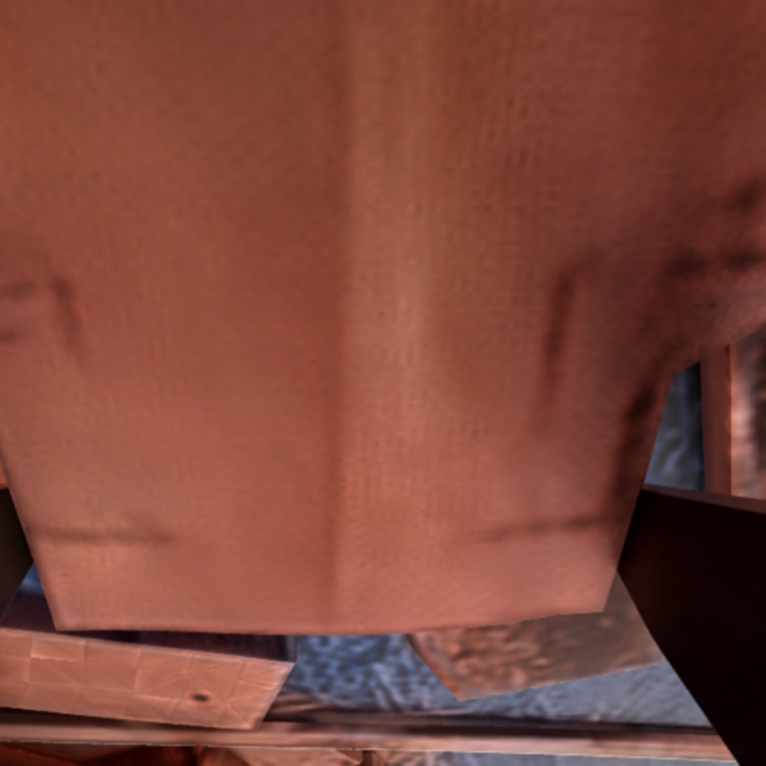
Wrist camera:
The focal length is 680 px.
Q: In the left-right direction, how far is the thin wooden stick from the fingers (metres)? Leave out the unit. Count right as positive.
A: -0.083
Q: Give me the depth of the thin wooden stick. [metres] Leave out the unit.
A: 0.174
